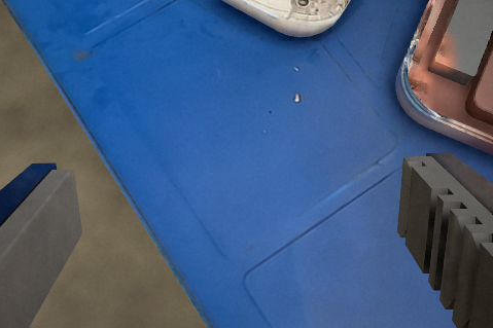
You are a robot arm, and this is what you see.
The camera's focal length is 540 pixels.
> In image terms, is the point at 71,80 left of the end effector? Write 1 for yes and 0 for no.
1
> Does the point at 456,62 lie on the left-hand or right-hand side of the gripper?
right
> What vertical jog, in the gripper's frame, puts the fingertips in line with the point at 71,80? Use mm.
down: 12
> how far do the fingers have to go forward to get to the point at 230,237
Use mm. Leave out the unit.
112
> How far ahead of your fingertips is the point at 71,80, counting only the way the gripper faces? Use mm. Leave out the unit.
152
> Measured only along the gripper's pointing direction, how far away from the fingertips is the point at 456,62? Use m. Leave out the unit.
0.145
